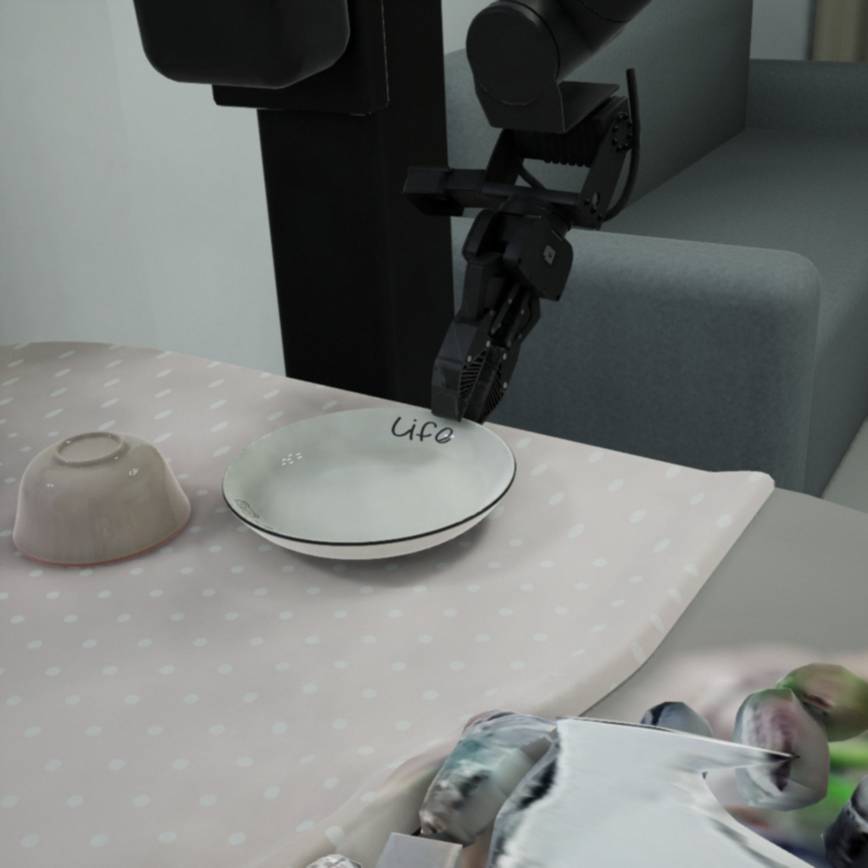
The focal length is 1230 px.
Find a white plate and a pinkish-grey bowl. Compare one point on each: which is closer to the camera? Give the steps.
White plate: at (342, 456), depth ≈ 95.3 cm
Pinkish-grey bowl: at (94, 518), depth ≈ 83.7 cm
Comparison: 83.7 < 95.3
Answer: pinkish-grey bowl
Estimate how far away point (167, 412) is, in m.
1.070
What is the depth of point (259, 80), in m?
1.098
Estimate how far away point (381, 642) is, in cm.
74.5
